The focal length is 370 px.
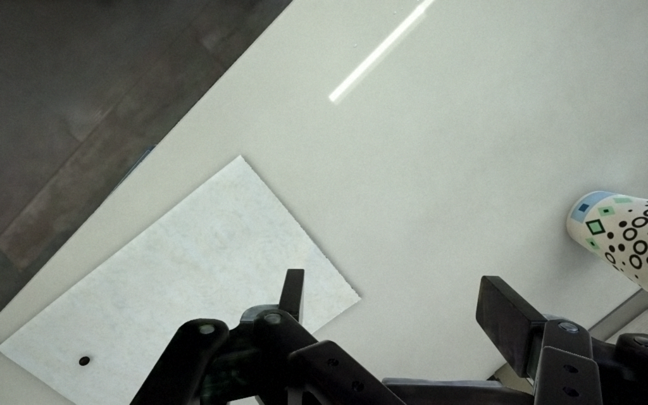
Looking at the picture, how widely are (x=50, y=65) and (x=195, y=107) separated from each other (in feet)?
3.353

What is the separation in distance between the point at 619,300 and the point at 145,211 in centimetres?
50.9

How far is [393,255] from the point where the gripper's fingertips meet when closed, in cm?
19.9

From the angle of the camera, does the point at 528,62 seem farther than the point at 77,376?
No

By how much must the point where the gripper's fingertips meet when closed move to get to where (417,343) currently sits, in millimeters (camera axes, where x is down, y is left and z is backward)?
(116, -73, -231)

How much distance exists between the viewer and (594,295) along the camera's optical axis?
0.409m

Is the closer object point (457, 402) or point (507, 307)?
point (457, 402)

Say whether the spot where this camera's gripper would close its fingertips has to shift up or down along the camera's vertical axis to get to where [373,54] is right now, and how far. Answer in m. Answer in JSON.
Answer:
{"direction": "up", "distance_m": 0.158}

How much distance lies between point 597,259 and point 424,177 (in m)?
0.224

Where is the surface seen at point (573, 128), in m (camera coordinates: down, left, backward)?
(-0.069, -0.233, -0.344)

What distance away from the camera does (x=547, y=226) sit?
0.373 metres

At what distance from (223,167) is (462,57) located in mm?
223

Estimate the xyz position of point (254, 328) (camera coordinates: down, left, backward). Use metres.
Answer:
(0.037, 0.020, -0.107)

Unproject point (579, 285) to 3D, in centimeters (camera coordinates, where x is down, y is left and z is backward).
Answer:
(9.1, -28.0, -40.2)

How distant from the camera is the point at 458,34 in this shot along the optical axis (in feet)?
0.999

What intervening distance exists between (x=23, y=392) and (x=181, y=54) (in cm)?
93.4

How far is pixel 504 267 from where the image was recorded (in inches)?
15.02

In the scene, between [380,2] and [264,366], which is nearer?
[264,366]

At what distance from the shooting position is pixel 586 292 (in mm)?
406

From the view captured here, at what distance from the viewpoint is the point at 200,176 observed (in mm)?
312

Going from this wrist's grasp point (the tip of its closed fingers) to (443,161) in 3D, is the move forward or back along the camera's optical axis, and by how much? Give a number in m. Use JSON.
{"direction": "forward", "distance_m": 0.171}

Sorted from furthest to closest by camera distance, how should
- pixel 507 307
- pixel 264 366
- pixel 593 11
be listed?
pixel 593 11
pixel 507 307
pixel 264 366

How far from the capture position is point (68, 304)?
1.076 feet

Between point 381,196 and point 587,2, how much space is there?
23.7 centimetres

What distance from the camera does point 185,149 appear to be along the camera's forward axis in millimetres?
304

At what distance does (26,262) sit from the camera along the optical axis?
3.860ft

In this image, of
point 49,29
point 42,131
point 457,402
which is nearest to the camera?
point 457,402
